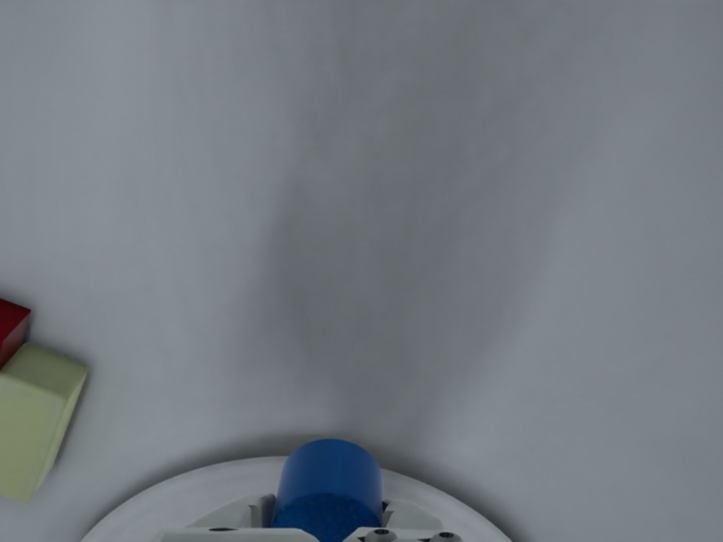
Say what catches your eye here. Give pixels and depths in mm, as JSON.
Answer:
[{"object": "pale yellow block", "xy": [0, 454], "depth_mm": 233}]

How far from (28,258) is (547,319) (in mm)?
148

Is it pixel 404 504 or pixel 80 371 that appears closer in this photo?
pixel 404 504

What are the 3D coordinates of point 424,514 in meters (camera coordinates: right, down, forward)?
(0.014, 0.053, 0.179)

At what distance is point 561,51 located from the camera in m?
0.21

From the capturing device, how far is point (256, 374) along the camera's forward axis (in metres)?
0.24

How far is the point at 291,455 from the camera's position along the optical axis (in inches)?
7.90

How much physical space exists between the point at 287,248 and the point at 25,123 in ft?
0.25

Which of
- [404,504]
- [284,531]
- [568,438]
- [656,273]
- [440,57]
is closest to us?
[284,531]

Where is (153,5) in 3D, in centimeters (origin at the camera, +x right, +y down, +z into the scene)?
(-5.2, -6.6, 20.5)

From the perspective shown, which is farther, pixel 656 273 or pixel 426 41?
pixel 656 273

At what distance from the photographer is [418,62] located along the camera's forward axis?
20.9 cm

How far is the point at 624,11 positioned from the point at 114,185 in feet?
0.46

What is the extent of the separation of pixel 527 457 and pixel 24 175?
168 mm

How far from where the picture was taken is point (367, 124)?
8.47 inches

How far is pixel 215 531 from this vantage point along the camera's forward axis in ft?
0.43

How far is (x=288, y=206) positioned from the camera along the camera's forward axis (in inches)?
8.83

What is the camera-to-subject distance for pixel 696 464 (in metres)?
0.25
